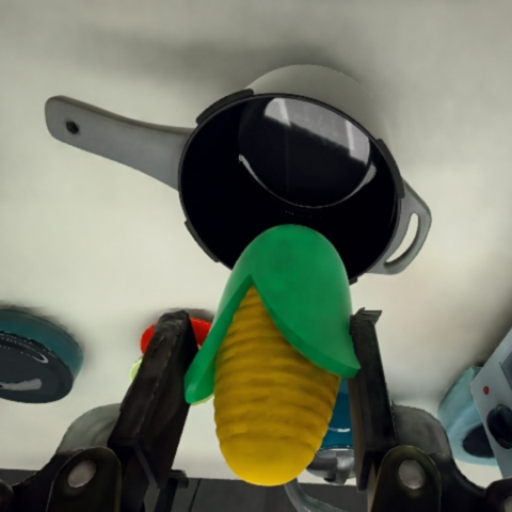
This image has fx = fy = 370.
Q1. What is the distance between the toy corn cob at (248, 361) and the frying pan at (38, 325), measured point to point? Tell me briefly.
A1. About 35.3 centimeters, straight-line.

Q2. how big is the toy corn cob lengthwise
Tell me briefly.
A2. close to 6.7 centimeters

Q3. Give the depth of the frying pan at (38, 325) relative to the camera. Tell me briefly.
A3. Estimated at 35.1 centimeters.

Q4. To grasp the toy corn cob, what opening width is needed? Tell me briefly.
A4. Close to 4.0 centimeters.

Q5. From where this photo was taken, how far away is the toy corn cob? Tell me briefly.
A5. Somewhere near 9.6 centimeters.

